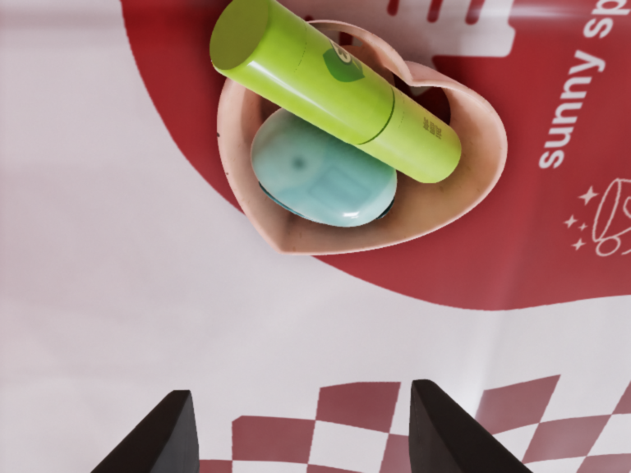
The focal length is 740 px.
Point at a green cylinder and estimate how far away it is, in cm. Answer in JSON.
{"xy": [260, 37], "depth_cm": 13.8}
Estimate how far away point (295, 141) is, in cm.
18.0
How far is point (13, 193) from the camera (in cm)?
20.6
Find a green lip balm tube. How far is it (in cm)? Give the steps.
Position in the image: (416, 158)
Edge pixels: (396, 169), (429, 112)
Span in the image = √((429 − 396)² + (169 − 112)²) = 66 px
Actual span ≈ 1.6 cm
Distance from the camera = focal length × actual span / span in the image = 740 × 1.6 / 66 = 17.9 cm
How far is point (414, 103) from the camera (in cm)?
17.6
